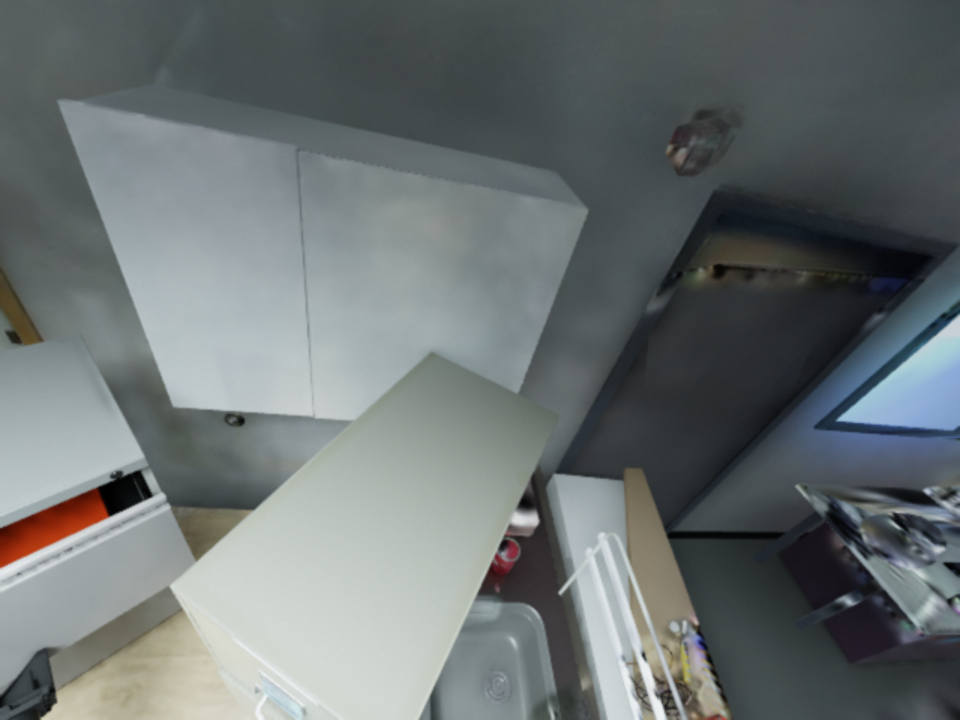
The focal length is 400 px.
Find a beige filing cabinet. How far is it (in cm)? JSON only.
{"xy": [356, 573], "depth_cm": 61.7}
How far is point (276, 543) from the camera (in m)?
0.625
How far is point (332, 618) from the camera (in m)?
0.565
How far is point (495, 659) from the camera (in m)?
1.370
